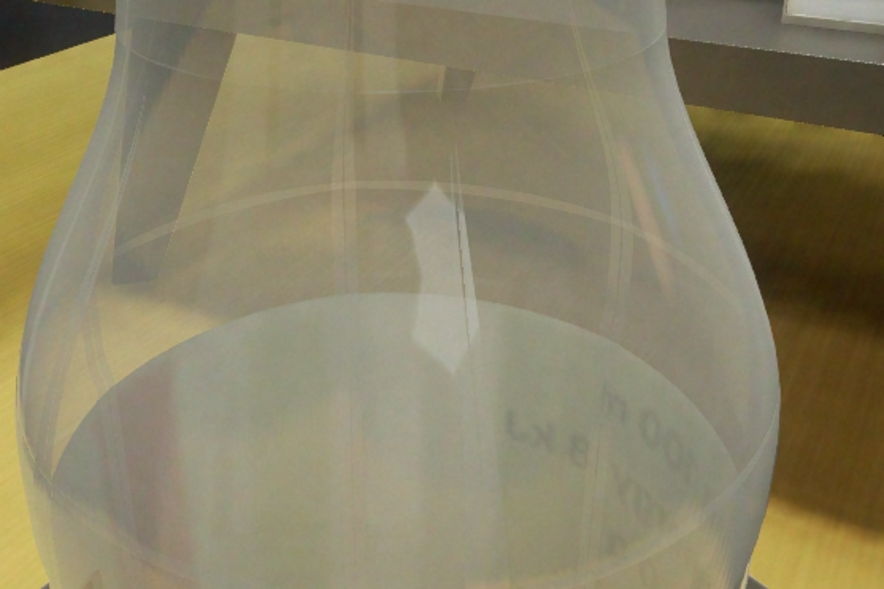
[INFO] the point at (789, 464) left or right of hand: Right
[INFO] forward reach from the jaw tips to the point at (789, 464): 166 millimeters
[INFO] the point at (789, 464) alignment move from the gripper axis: Right 123 millimeters; down 105 millimeters
